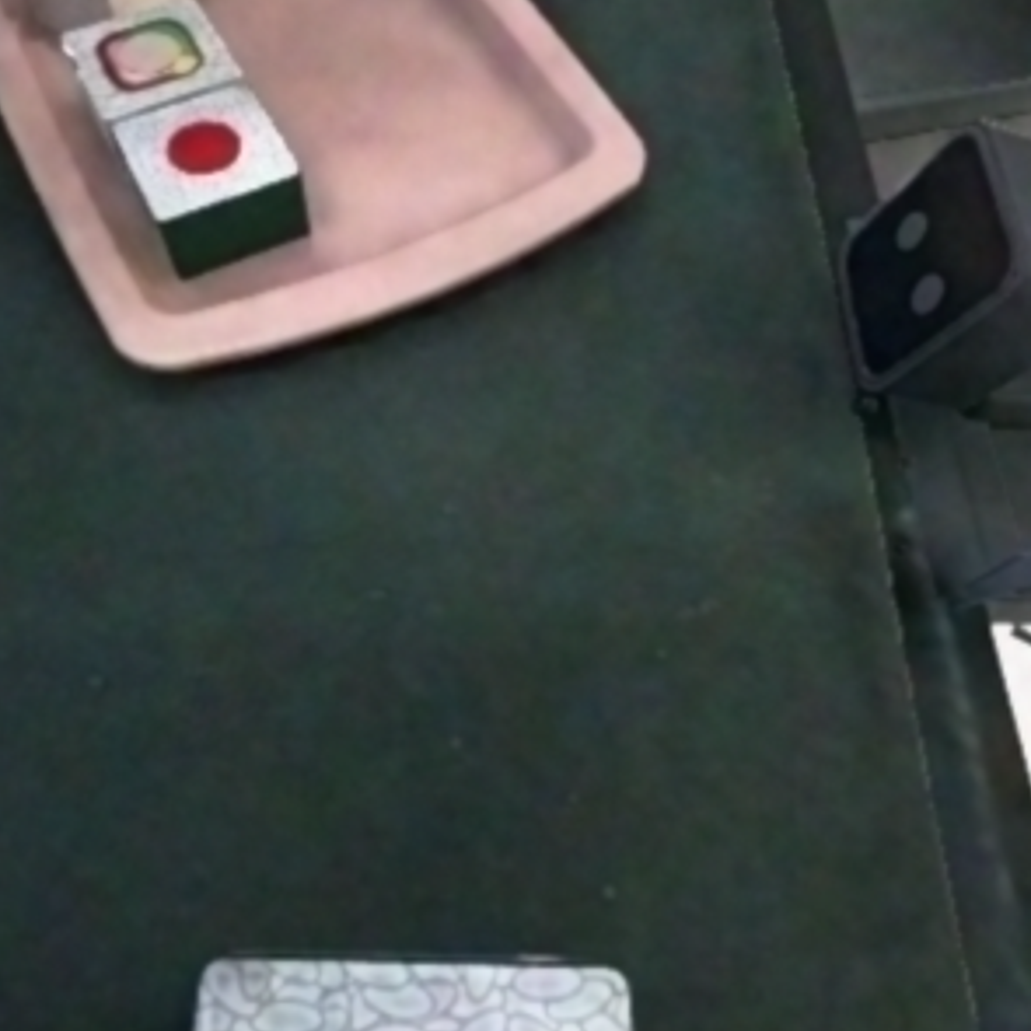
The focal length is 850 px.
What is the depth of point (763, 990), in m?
0.152
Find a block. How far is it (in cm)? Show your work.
Location: (235, 159)
Edge pixels: (188, 101), (245, 258)
Span in the image = √((245 − 188)² + (258 − 101)²) = 167 px
Actual span ≈ 4.1 cm
Depth = focal length × actual span / span in the image = 850 × 4.1 / 167 = 20.9 cm
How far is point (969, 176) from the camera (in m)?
0.179
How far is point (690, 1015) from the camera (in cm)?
15.0
